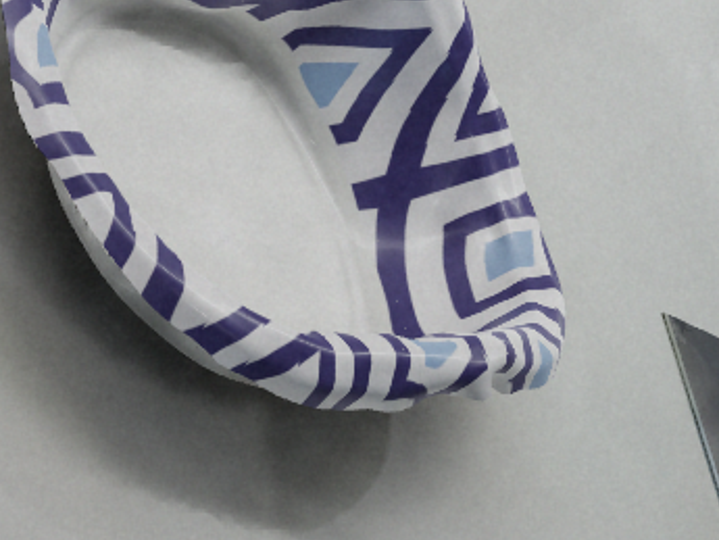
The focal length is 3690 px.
Judge whether the purple patterned paper bowl at x=211, y=11 lies more than 1 metre away from the camera. True or false? -> false
Judge whether the point at x=65, y=190 lies more than 0.9 metres away from the camera. True or false? -> false
Judge whether the point at x=94, y=126 lies more than 0.5 metres away from the camera. True or false? -> true
